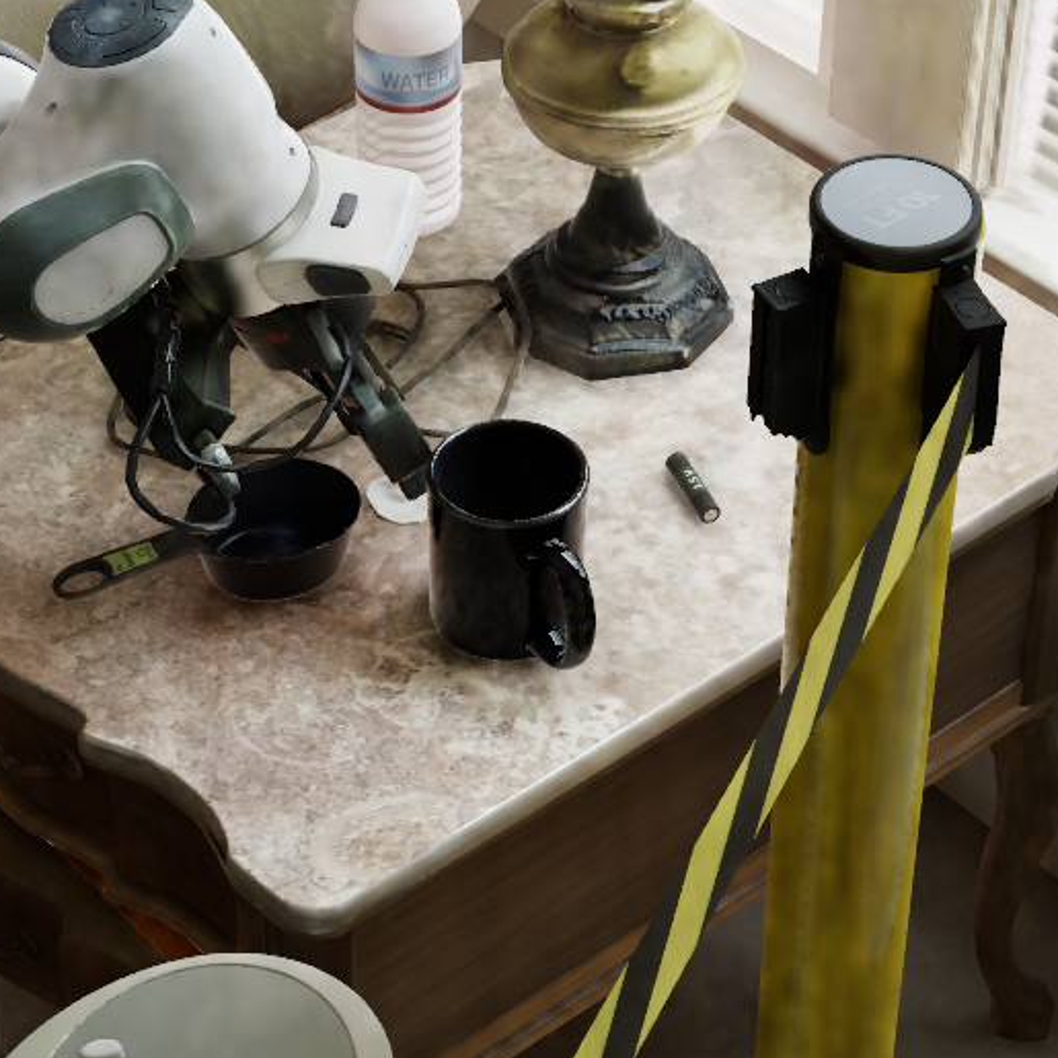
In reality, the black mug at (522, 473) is 0.08m wide.
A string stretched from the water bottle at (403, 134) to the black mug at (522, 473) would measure 0.30m.
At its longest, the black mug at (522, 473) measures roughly 0.13m.
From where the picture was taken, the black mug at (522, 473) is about 1.69m away.
